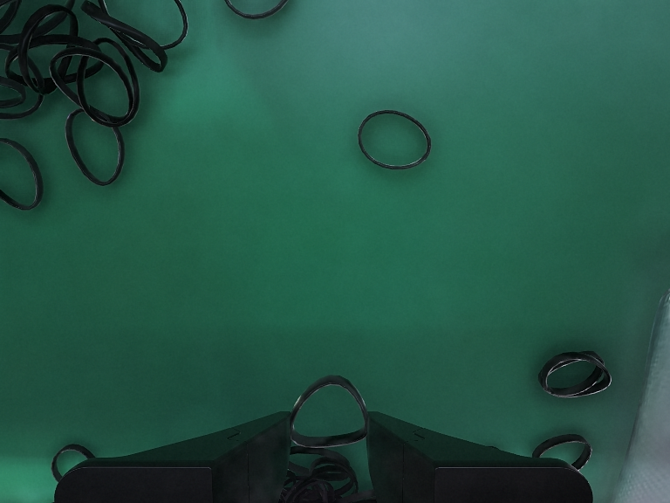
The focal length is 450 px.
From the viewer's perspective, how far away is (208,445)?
0.10 m

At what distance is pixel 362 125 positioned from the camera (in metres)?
0.17

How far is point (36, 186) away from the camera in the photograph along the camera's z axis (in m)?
0.18

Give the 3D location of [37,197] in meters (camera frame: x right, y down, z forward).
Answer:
(-0.123, -0.022, 0.185)

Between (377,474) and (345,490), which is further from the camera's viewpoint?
(345,490)

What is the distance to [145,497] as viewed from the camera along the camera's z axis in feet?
0.27

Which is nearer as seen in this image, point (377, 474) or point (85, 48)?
point (377, 474)

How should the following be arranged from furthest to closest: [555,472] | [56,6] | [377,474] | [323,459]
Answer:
[323,459], [56,6], [377,474], [555,472]

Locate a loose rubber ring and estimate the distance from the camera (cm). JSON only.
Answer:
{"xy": [318, 444], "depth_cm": 15.0}

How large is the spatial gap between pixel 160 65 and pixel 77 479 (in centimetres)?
14.3

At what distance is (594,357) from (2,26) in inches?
10.85

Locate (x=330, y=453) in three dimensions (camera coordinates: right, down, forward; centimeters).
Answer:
(-0.2, 10.1, 22.4)

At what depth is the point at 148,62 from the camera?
16.9 centimetres

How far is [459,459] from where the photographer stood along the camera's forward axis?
0.08 m

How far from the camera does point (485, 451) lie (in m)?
0.09

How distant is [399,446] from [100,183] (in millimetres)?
155

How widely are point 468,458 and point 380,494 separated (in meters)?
0.05

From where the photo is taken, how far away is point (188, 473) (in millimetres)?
80
